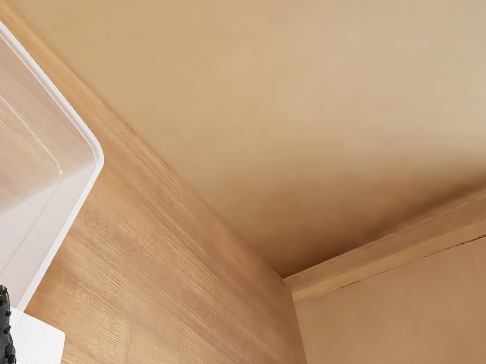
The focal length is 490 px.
Figure out if the end effector must move up or down in its own image frame to point at the spot at pixel [20, 328].
Down, in the image.

What's the distance to the spot at pixel [20, 328] from the camera position (cm)? Round it.
The spot at pixel [20, 328] sits about 32 centimetres away.

How deep is the spot at pixel [76, 296] relative to the fingertips, in the gripper's pointing direction (cm)? Round it.
I'd say 29 centimetres.

How far is the spot at pixel [20, 328] laterally from where the fingertips are (cm)? Round it.
About 16 centimetres to the left, I think.

